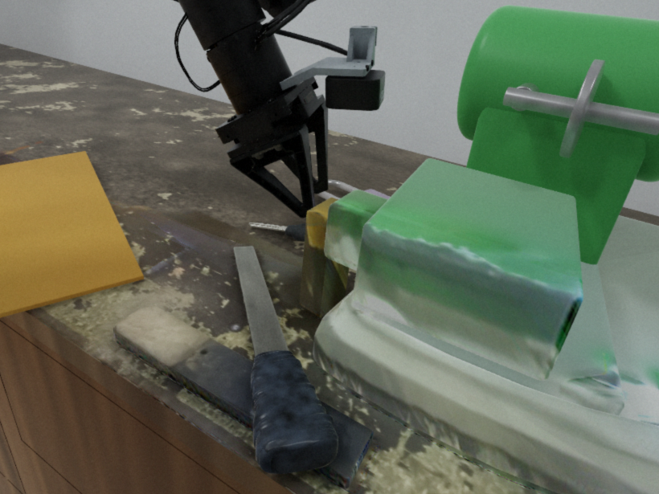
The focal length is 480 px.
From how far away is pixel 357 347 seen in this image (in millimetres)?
286

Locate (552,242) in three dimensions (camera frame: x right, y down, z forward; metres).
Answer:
(0.120, -0.002, 0.264)

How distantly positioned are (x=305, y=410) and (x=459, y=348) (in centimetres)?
9.4

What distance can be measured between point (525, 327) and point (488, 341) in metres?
0.022

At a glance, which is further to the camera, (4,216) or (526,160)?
(4,216)

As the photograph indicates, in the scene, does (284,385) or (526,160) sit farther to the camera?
(526,160)

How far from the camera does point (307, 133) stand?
0.381 metres

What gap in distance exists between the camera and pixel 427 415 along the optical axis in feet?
0.869

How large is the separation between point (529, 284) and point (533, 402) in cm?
6.4

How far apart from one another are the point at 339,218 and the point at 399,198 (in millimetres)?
39

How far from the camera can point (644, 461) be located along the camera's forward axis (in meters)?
0.236

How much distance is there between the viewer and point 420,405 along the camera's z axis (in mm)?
266

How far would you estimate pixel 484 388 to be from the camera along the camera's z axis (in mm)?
256

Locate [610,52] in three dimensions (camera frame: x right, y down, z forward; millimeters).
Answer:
(179, -124, 313)

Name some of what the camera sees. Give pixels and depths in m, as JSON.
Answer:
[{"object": "metal file", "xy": [278, 382], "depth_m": 0.260}, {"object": "key cutting machine", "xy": [489, 304], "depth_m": 0.243}, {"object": "yellow board", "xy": [44, 222], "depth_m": 0.429}, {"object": "flat bar", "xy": [178, 352], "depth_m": 0.297}]

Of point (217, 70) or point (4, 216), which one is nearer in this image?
point (217, 70)

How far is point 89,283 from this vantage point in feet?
1.171

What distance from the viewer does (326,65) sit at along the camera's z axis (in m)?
0.366
